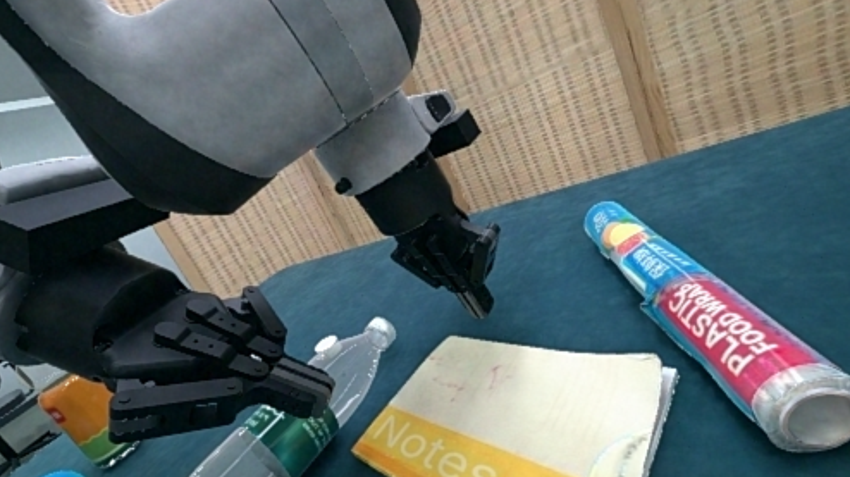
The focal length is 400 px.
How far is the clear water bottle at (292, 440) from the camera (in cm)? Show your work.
Physical size ≈ 6.2 cm
Edge pixels: (260, 408), (312, 460)
Size in pixels = √((312 - 260)² + (460 - 408)²) = 74 px
Distance from the camera = focal length · physical size / size in pixels = 400 · 6.2 / 74 = 33.5 cm
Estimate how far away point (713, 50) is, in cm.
74.2
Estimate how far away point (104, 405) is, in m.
0.503
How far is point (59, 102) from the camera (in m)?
0.164
